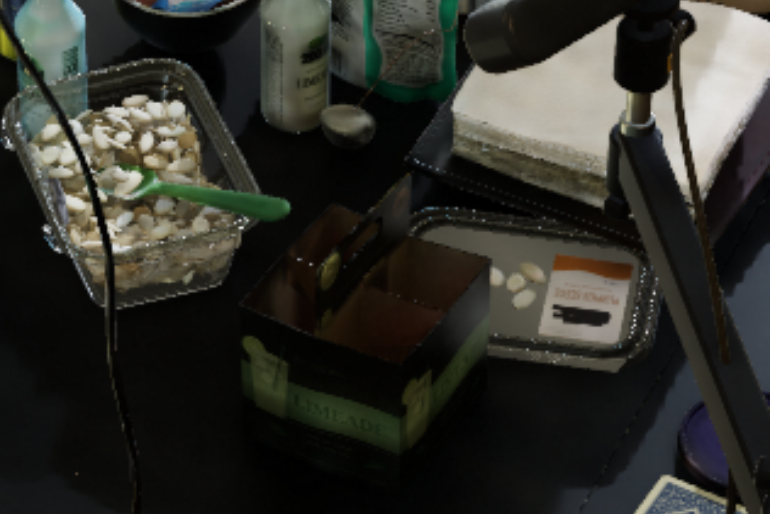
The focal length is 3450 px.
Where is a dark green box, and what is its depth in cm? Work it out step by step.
Pixel: (371, 403)
Endpoints: (278, 447), (450, 246)
Apparent size = √((450 - 278)² + (447 - 246)²) = 265 px
True size ≈ 16.5 cm
Distance from the camera = focal length · true size / apparent size = 3450 · 16.5 / 265 = 214.8 cm
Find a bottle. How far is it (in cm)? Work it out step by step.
Pixel: (300, 10)
Endpoints: (261, 38), (328, 38)
Apparent size = 328 - 261 = 67 px
True size ≈ 4.6 cm
Distance from the camera = focal length · true size / apparent size = 3450 · 4.6 / 67 = 236.9 cm
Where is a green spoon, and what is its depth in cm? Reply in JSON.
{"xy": [210, 198], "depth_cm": 225.1}
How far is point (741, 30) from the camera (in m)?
2.308
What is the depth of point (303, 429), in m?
2.135
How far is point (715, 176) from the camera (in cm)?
227.1
